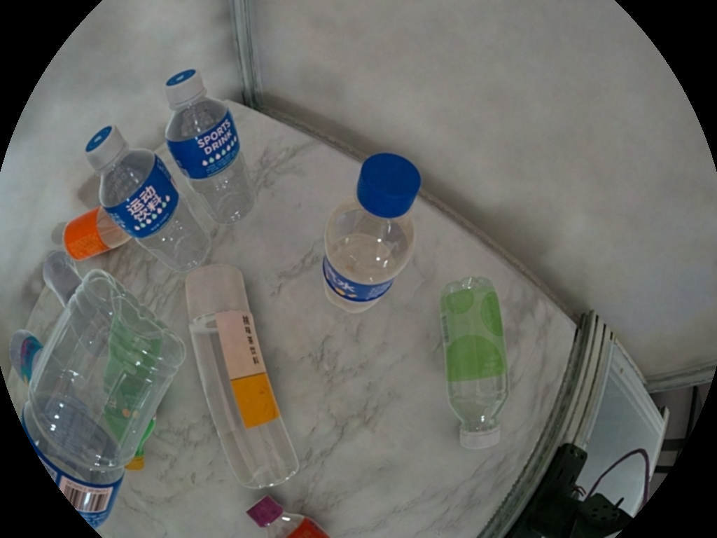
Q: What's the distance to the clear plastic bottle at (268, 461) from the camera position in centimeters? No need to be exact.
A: 14
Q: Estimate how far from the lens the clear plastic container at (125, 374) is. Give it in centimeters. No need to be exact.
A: 6
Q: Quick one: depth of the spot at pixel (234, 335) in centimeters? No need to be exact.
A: 18
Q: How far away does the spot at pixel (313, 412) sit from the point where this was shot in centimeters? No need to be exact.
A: 21
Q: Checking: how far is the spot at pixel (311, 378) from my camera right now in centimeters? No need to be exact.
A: 22
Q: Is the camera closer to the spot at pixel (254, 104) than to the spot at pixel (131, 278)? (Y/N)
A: N
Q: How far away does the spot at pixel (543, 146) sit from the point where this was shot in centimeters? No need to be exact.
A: 21
